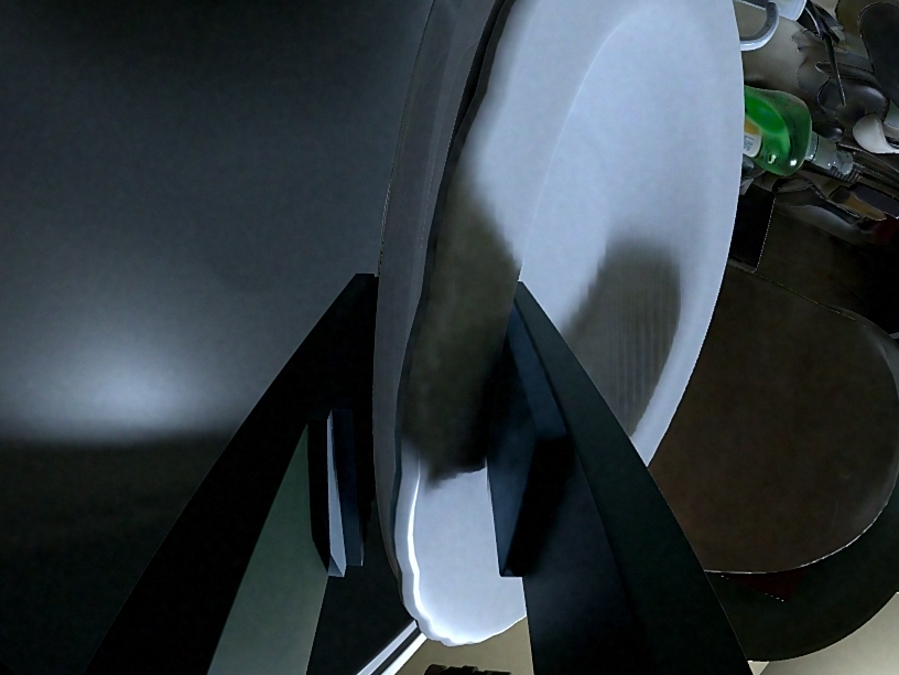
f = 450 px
Looking through the wrist camera, the vertical separation between the gripper's forward line and pixel (236,51) is 3.2 inches up.
Moving straight along its axis, the tool tip reaches the level of pixel (236,51) after 3.8 inches.
With respect to the fingers, pixel (236,51) is located on the left.
